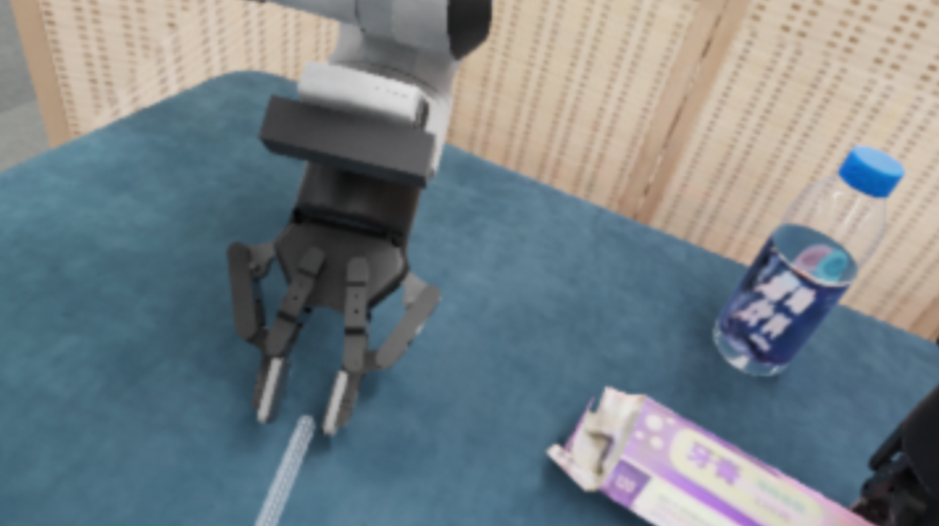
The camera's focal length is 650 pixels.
### In the real world, how wide is the clear bottle near <777, 314>? Say it as you would aloud.
Seventy millimetres

